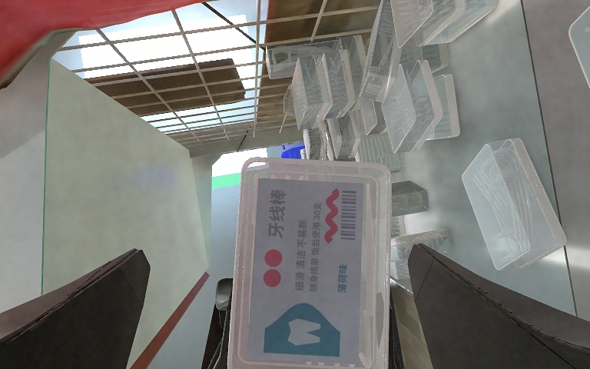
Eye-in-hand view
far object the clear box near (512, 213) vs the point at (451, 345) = the clear box near (512, 213)
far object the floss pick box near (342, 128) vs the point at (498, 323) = the floss pick box near (342, 128)
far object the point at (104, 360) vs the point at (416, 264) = the point at (416, 264)
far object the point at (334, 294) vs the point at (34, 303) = the point at (334, 294)
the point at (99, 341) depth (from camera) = 115 mm
